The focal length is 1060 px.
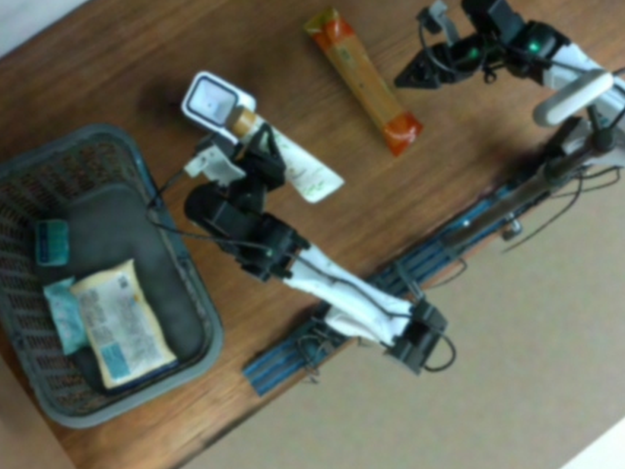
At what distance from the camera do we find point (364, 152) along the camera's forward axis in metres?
1.972

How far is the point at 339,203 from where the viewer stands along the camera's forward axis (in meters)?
1.957

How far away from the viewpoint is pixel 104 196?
1.923 meters

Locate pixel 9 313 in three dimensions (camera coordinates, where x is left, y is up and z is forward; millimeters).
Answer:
(469, -122, 1652)

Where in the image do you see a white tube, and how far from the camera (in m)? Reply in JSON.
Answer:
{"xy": [321, 181], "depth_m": 1.673}

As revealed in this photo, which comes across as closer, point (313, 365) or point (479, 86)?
point (313, 365)

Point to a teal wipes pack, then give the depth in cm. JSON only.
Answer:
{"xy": [66, 303], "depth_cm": 184.0}

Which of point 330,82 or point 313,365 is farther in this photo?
point 330,82

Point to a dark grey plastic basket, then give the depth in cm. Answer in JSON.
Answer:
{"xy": [168, 269], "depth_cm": 190.6}

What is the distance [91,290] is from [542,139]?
2.872ft

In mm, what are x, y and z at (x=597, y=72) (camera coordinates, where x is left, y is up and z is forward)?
(-287, 163, 1054)

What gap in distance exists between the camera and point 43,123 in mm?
1969

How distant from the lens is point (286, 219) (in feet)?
6.400

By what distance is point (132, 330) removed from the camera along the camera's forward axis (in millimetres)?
1859

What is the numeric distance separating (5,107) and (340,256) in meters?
0.678

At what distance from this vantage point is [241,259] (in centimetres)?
147.7

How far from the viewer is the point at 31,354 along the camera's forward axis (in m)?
1.657

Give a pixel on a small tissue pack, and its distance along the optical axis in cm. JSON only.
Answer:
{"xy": [53, 237], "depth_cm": 188.4}

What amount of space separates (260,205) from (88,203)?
496mm

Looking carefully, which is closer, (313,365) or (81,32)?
(313,365)

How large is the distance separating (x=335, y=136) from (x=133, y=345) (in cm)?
53.1
